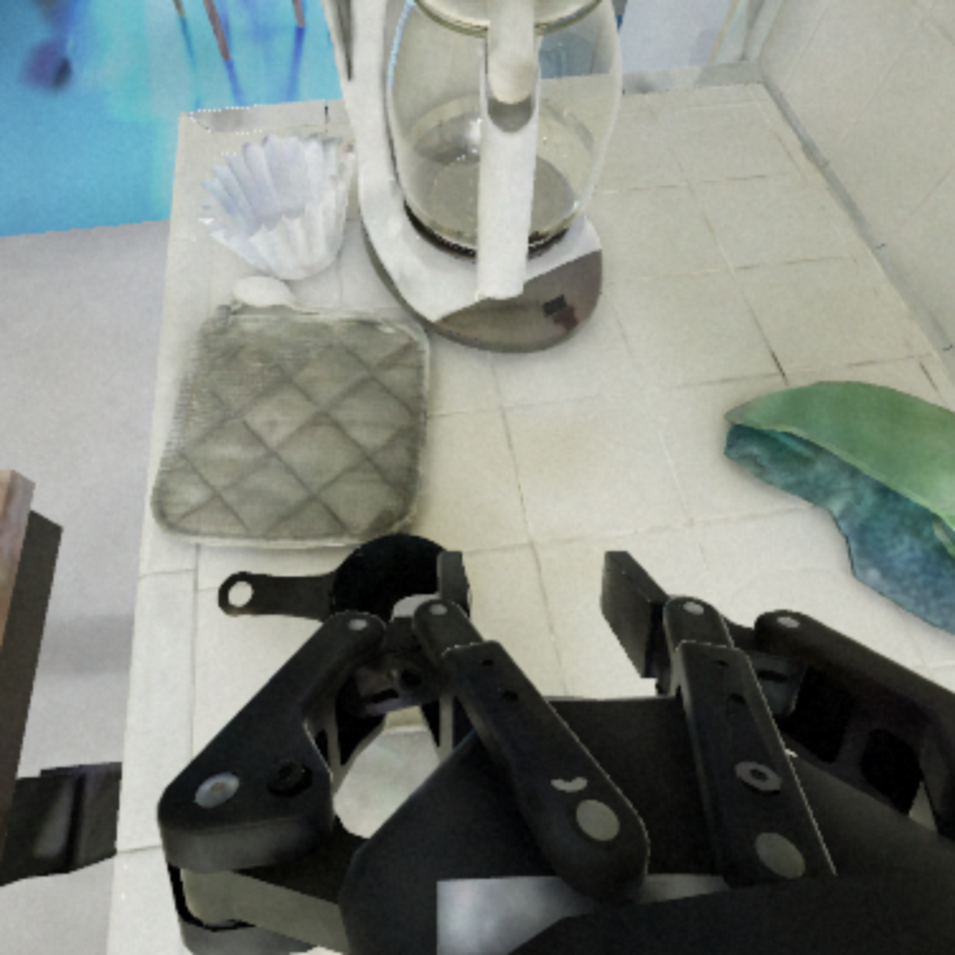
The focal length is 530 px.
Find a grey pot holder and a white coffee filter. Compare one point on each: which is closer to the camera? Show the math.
Grey pot holder: pixel (283, 443), depth ≈ 38.0 cm
White coffee filter: pixel (290, 201), depth ≈ 48.3 cm
Comparison: 38.0 < 48.3
Answer: grey pot holder
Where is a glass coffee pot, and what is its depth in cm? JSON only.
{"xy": [544, 74], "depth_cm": 28.4}
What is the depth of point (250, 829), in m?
0.07
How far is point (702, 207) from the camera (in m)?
0.49
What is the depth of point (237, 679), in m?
0.32
